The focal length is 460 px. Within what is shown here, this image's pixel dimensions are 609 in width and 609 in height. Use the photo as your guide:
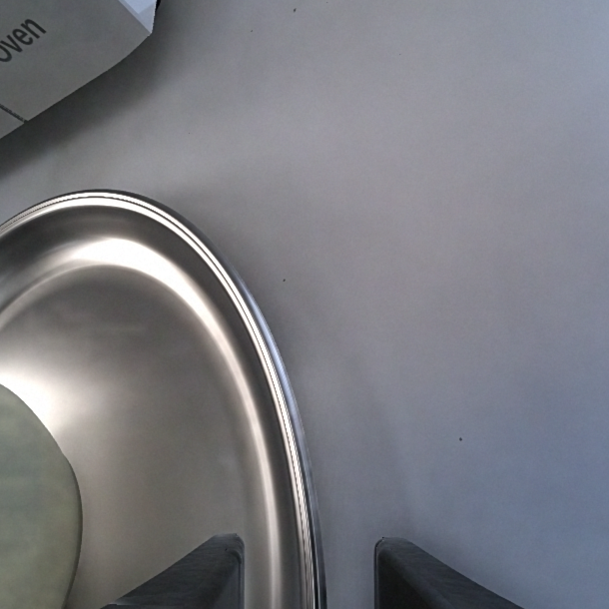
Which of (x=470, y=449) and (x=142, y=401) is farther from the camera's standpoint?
(x=142, y=401)

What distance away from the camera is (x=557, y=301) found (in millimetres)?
95

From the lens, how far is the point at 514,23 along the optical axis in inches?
4.72

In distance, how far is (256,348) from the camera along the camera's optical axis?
105 millimetres

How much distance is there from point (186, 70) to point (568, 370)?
0.597 ft

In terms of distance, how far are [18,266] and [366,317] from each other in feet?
0.538

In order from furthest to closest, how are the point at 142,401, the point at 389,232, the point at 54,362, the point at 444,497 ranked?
the point at 54,362, the point at 142,401, the point at 389,232, the point at 444,497

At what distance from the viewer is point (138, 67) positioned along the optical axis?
21.4 centimetres

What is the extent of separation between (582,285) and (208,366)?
0.097 metres

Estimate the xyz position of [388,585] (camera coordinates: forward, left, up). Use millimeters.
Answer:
(67, -13, -42)

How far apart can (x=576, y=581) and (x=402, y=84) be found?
12.5 cm

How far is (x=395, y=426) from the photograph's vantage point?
0.340 ft

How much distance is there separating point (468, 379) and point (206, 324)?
3.05 inches

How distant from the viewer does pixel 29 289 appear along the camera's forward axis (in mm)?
198

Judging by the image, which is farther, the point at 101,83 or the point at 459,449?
the point at 101,83

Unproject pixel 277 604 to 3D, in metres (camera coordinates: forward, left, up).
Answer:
(0.101, 0.006, -0.067)

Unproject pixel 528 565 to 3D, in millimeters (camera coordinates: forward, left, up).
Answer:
(84, -41, -48)

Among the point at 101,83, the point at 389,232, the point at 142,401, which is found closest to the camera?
the point at 389,232

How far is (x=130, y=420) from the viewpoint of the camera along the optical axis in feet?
0.474

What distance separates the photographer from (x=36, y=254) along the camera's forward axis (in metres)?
0.192

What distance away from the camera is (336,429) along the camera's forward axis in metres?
0.111

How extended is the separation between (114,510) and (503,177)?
14.2cm

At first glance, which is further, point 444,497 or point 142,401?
point 142,401
